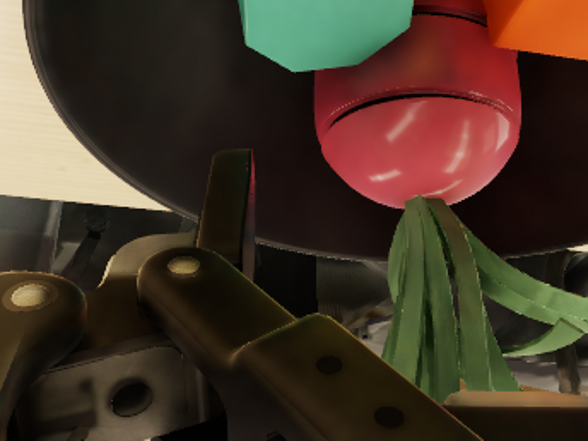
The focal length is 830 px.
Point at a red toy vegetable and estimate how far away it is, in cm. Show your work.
Position in the image: (429, 351)
Opposite edges: (367, 107), (517, 355)
Apparent span = √((517 - 367)² + (355 - 107)²) = 290 px
Physical span ≈ 6.7 cm
Distance = focal length · physical span / apparent span = 830 · 6.7 / 290 = 19.2 cm
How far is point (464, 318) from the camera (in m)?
0.176
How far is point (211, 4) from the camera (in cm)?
21.2
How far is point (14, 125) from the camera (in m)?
0.290
